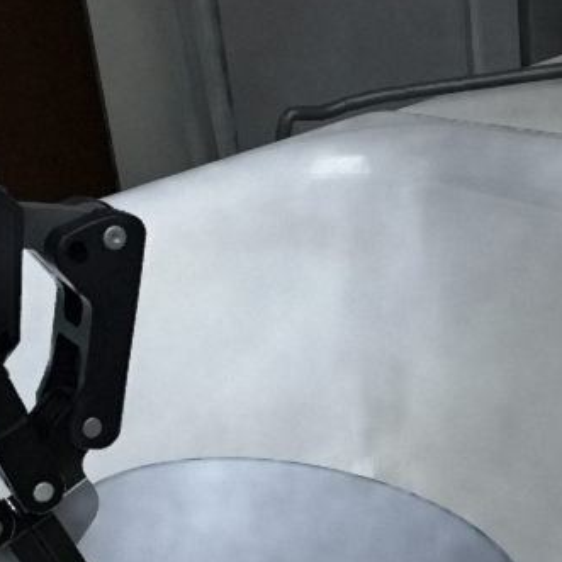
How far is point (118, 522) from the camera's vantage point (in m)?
0.379

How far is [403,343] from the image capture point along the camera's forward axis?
25.63 inches

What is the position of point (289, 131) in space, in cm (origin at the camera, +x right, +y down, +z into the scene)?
(0.4, -8.9, 75.0)

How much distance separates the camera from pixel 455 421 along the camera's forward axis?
2.074 ft

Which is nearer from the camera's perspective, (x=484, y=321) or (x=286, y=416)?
(x=484, y=321)

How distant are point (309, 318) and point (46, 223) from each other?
0.368 meters

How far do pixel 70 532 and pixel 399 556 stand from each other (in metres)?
0.131

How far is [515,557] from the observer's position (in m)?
0.595

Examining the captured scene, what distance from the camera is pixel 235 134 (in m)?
1.849

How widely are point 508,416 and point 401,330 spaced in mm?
77

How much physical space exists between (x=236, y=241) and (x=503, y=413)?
0.153m

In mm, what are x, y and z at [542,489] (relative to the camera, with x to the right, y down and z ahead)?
(122, 99, 591)

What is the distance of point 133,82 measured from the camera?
79.82 inches

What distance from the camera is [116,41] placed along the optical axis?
2.031 metres

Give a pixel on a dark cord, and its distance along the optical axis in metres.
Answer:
[303,114], 0.748 metres

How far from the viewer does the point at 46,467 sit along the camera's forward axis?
29.0 centimetres
